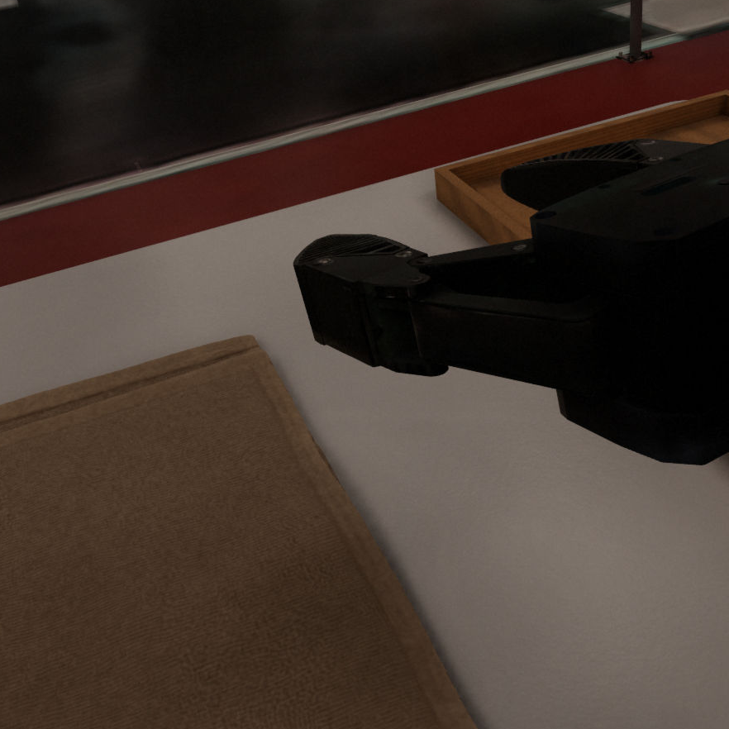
Find the depth of the point at (543, 182). A rough figure will do. 14 in.
Depth to the point at (230, 520), please. A rough figure will do. 17 in.
What's the 3D distance the point at (648, 120) to the point at (593, 409)? A rough figure will do. 23 in.
I wonder if the point at (593, 409) is further away from the camera than the point at (359, 568). (Y/N) N.
which of the point at (408, 632) and the point at (526, 260) does the camera see from farther away The point at (408, 632).
